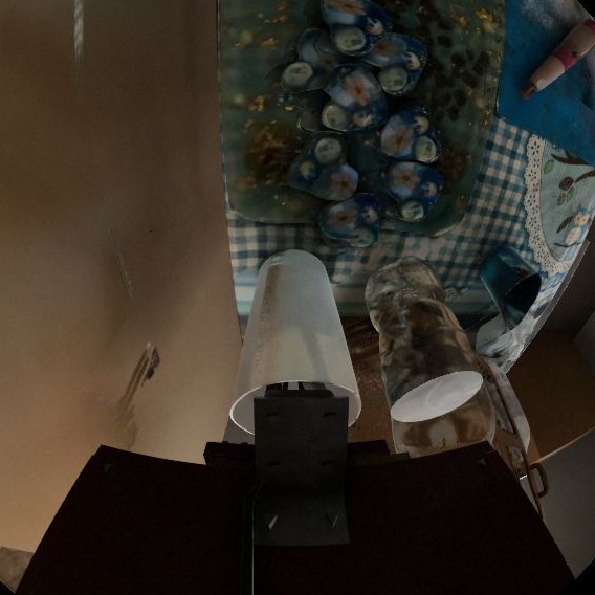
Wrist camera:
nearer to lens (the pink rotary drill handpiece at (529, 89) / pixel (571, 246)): pink rotary drill handpiece at (529, 89)
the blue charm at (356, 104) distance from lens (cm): 15.2
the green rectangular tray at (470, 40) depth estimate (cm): 11.5
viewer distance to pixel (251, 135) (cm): 17.2
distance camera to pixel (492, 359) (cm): 35.0
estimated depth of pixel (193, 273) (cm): 68.0
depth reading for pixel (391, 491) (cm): 7.5
